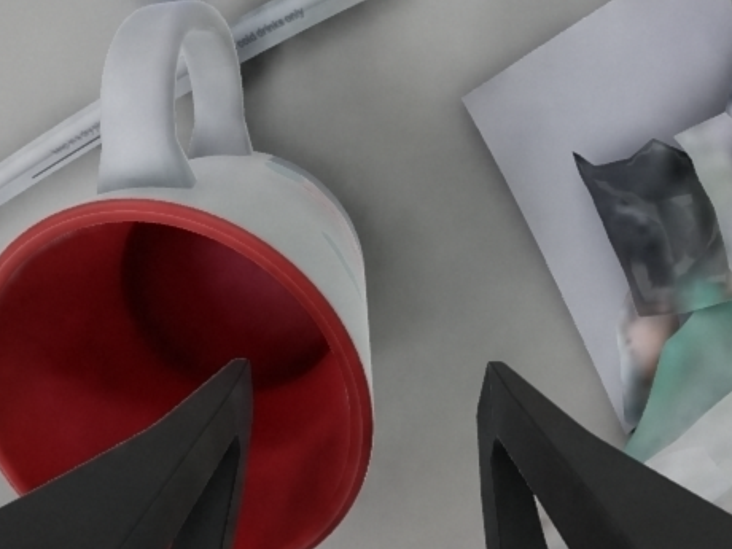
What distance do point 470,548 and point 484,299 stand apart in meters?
0.106

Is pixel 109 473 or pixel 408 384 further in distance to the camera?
pixel 408 384

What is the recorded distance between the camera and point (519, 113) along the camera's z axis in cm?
17.7

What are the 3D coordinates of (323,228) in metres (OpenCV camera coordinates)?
(-0.009, -0.010, 0.133)

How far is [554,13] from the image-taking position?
172 mm

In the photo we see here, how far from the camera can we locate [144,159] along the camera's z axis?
0.100 m

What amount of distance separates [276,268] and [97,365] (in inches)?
3.53

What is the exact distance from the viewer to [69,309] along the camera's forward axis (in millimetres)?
143

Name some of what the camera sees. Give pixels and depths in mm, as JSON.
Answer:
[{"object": "white paper wrapped straw", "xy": [21, 166], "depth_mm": 170}, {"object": "pale green wrapper", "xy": [731, 331], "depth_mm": 182}]

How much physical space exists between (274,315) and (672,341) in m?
0.133

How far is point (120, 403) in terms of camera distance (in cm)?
15.6

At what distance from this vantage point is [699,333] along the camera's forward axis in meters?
0.186

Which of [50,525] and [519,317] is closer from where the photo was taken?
[50,525]

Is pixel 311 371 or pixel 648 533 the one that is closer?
pixel 648 533

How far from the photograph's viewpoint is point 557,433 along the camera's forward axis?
0.078 m

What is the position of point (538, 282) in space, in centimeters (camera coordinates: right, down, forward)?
(5.7, 0.3, 19.6)

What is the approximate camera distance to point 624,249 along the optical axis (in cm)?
18.7

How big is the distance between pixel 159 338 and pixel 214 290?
2.6cm
